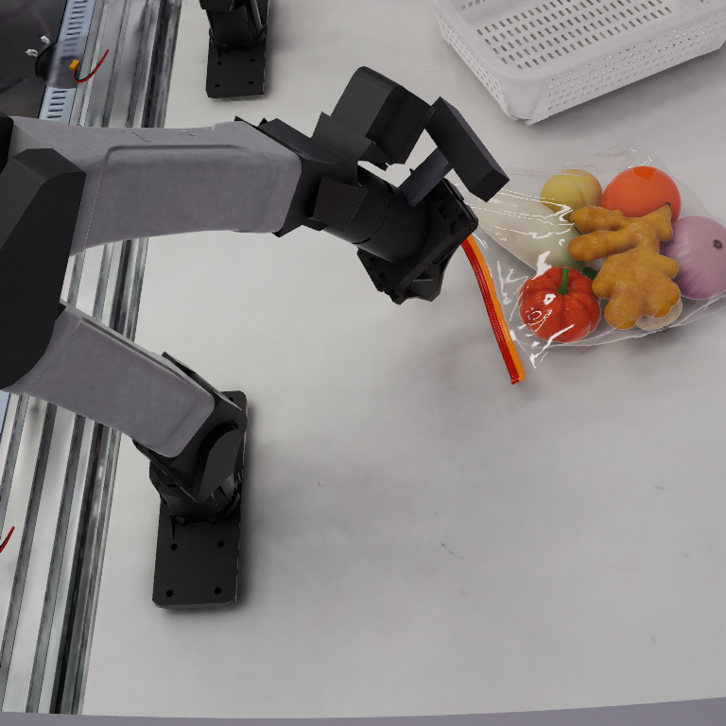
Query: Which is at less depth: the surface at 134,172 or the white plastic basket located at 685,17?
Result: the surface at 134,172
Query: Could you estimate how far the surface at 647,96 is from the camera? I need it in centimeters. No need to be exact.
Result: 101 cm
Query: Say the depth of the surface at 713,125. I need it in centimeters. No need to be exact.
Result: 98 cm
Query: The surface at 720,413 farther than the surface at 137,404 by? I need it in centimeters. No need to be exact.
Result: 20 cm
Query: How far apart, point to point, are the surface at 134,172 and the white plastic basket located at 685,17? I need it in centimeters. No need to be exact.
Result: 69 cm
Query: Check: the surface at 594,439 nearer than 100 cm to camera? (yes/no)
Result: yes
Query: Please report the distance between the lens and the surface at 493,626. I need it in centimeters. No need to be exact.
Result: 72 cm
